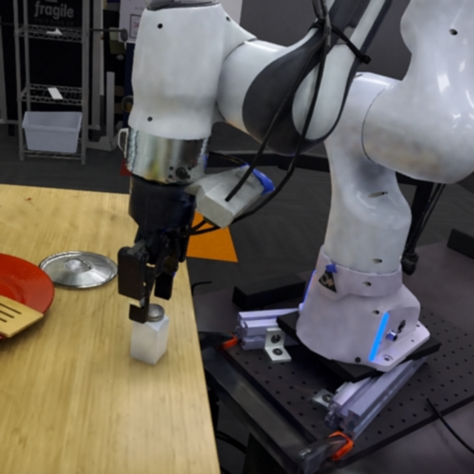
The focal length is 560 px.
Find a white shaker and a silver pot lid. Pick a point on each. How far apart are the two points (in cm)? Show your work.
White shaker: at (153, 345), depth ≈ 68.9 cm
Silver pot lid: at (77, 268), depth ≈ 89.6 cm
Offset in the image plane ≈ 17.3 cm
Depth offset = 89.6 − 68.9 = 20.7 cm
Distance = √(offset in the image plane² + depth offset²) = √(17.3² + 20.7²) = 27.0 cm
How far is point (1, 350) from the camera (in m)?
0.684
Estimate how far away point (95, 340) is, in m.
0.730
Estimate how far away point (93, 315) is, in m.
0.783
